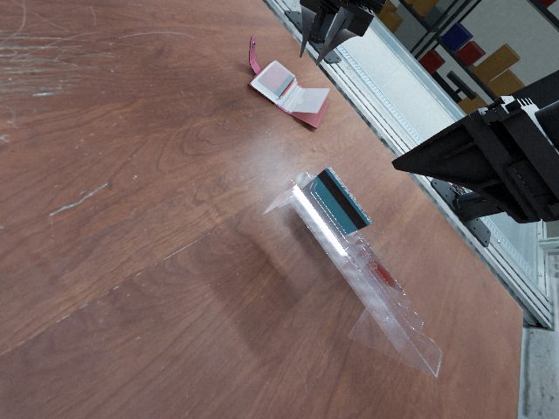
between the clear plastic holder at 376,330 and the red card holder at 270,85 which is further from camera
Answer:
The red card holder
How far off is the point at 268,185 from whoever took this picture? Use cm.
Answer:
25.3cm
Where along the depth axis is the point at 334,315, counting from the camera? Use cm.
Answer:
21.9cm
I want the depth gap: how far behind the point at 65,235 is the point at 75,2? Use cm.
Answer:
9.1cm
